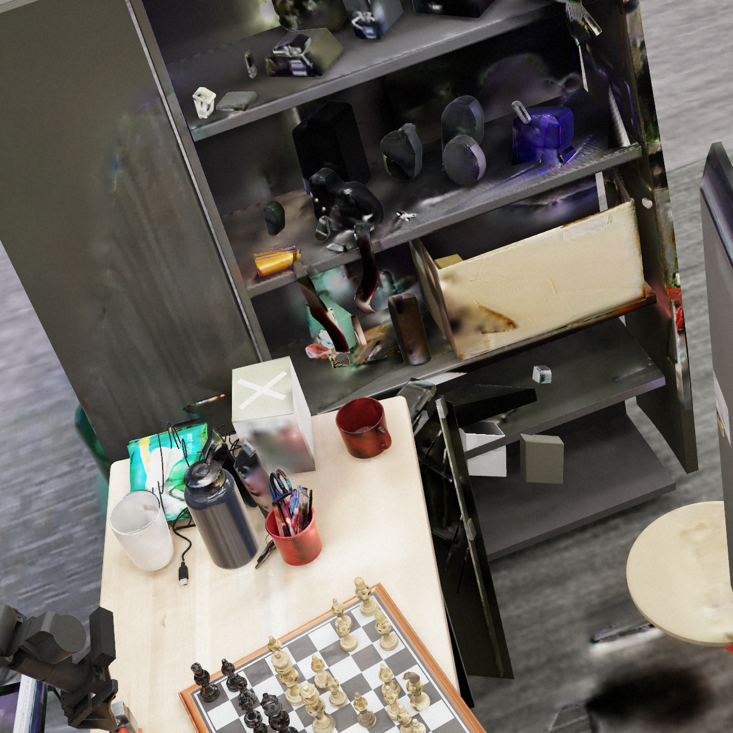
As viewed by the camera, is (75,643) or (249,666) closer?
(75,643)

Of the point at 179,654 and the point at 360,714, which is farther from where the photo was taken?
the point at 179,654

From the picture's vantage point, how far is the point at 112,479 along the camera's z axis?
2.589 m

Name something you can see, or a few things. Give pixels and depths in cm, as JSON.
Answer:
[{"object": "dark water bottle", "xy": [239, 549], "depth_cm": 230.6}, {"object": "white cup", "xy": [134, 529], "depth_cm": 240.4}, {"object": "cream bishop", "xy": [391, 643], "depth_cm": 210.6}, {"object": "tan chess rook", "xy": [365, 609], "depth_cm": 216.7}, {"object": "red mug", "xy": [363, 426], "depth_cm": 252.4}]

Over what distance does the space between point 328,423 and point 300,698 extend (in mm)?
648

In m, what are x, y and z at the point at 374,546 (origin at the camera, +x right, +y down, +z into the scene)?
(0.013, 0.313, 2.309)

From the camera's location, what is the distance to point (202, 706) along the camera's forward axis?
2.111m

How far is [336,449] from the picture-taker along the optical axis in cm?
251.1

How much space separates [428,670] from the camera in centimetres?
206.5

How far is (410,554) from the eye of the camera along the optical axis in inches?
89.66

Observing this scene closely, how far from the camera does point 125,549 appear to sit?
234.1 centimetres

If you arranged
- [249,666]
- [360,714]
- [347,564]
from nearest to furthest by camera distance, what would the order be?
[360,714], [249,666], [347,564]

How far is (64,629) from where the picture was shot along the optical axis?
6.206ft

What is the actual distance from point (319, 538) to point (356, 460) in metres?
0.214

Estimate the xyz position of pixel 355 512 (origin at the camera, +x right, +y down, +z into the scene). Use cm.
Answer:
(-2.0, 26.1, 238.0)

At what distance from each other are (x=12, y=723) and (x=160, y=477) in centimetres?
50.7

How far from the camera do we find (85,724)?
1.995 meters

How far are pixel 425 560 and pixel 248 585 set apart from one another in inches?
12.26
